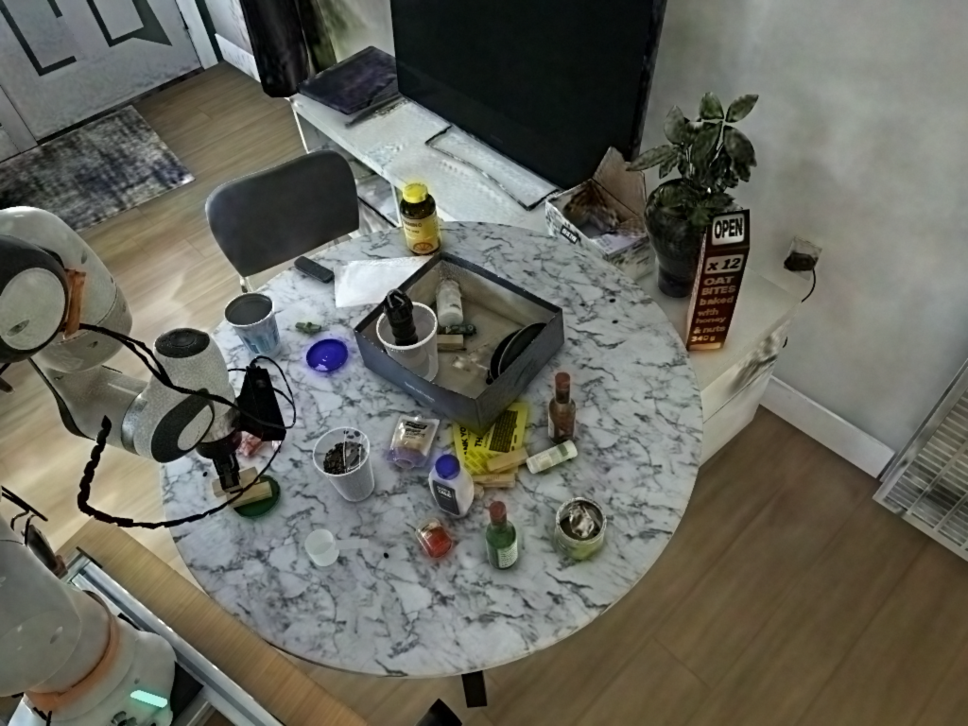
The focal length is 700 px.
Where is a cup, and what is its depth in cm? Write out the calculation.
Position in the image: (362, 486)
Edges: (317, 468), (370, 461)
Size in pixels = √((370 − 317)² + (468 − 461)²) = 53 px
Real size ≈ 9.0 cm
Depth = focal length × real size / size in pixels = 700 × 9.0 / 53 = 118.9 cm
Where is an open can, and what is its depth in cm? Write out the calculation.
Position in the image: (585, 513)
Edges: (574, 558), (585, 497)
Size in pixels = √((585 − 574)² + (558 − 497)²) = 62 px
Real size ≈ 10.0 cm
Depth = focal length × real size / size in pixels = 700 × 10.0 / 62 = 112.9 cm
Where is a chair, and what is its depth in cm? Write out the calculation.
Position in the image: (279, 201)
Edges: (220, 247), (354, 177)
Size in pixels = √((354 − 220)² + (247 − 177)²) = 151 px
Real size ≈ 42.5 cm
Depth = focal length × real size / size in pixels = 700 × 42.5 / 151 = 197.0 cm
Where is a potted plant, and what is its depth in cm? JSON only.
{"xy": [675, 221], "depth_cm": 147.7}
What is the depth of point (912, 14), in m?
1.28
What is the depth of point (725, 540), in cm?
192.5
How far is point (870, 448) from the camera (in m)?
1.96
